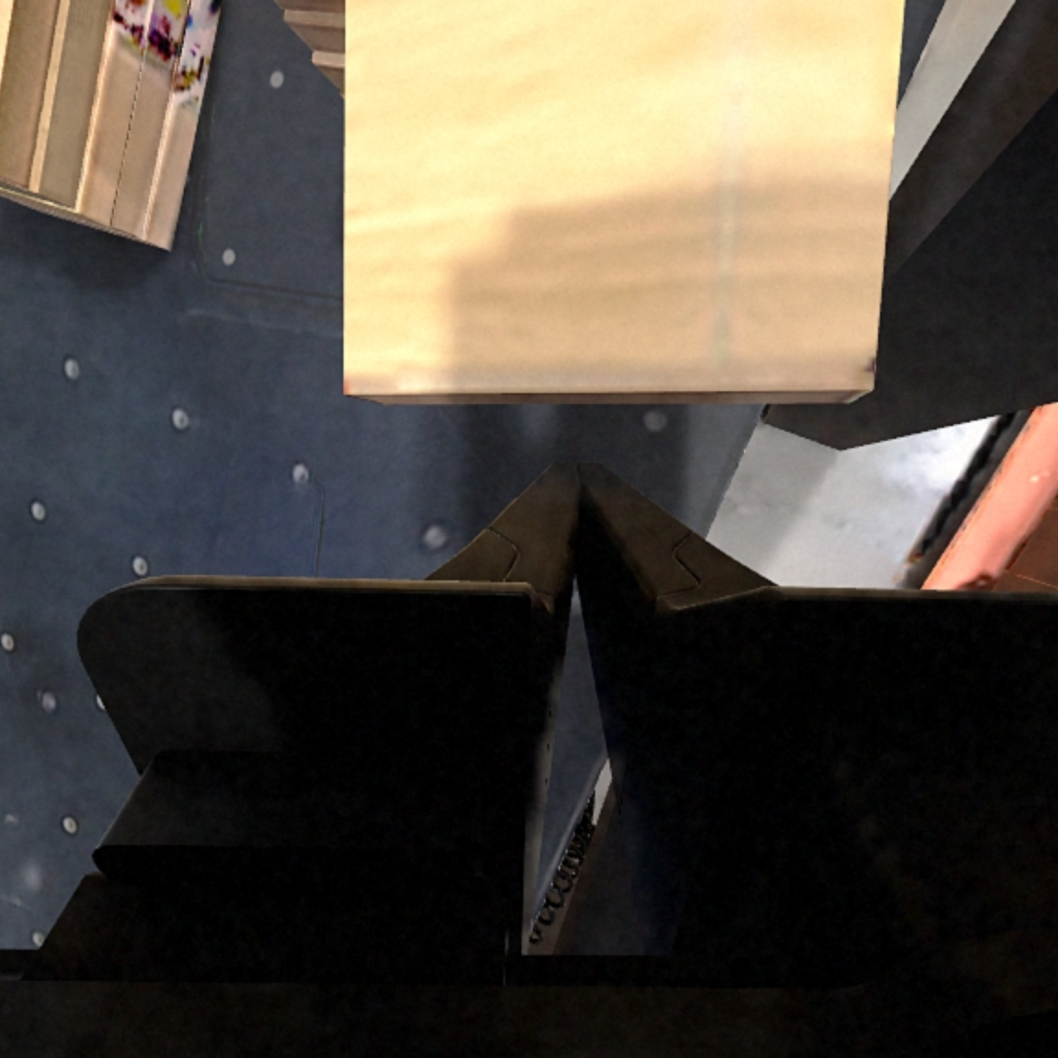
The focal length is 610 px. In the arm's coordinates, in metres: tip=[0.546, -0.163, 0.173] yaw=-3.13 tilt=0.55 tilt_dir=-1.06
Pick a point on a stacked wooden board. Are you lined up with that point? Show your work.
Stacked wooden board: pixel (331, 24)
Where the gripper would land: (650, 484)
Offset right in the image ≈ -0.096 m
Offset up in the image ≈ 0.141 m
Image right, in the arm's axes = (cos(yaw), sin(yaw)) = (cos(-3.13), sin(-3.13)) = (-1.000, -0.012)
Image up, in the arm's axes = (-sin(yaw), cos(yaw)) = (0.012, -1.000)
Move = offset right × image right + offset up × image up = -0.096 × (-1.000, -0.012) + 0.141 × (0.012, -1.000) = (0.098, -0.140) m
New position = tip + move = (0.546, -0.163) + (0.098, -0.140) = (0.644, -0.303) m
Length of the move = √(0.098² + (-0.140)²) = 0.171 m
Lined up (within 0.02 m)? 0.171 ≥ 0.02, so no
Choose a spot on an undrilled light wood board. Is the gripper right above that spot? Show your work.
Undrilled light wood board: pixel (87, 32)
Where the gripper would land: (650, 484)
Offset right in the image ≈ -0.223 m
Offset up in the image ≈ 0.174 m
Image right, in the arm's axes = (cos(yaw), sin(yaw)) = (cos(-3.13), sin(-3.13)) = (-1.000, -0.012)
Image up, in the arm's axes = (-sin(yaw), cos(yaw)) = (0.012, -1.000)
Move = offset right × image right + offset up × image up = -0.223 × (-1.000, -0.012) + 0.174 × (0.012, -1.000) = (0.225, -0.171) m
New position = tip + move = (0.546, -0.163) + (0.225, -0.171) = (0.771, -0.334) m
Length of the move = √(0.225² + (-0.171)²) = 0.283 m
Lined up (within 0.02 m)? 0.283 ≥ 0.02, so no
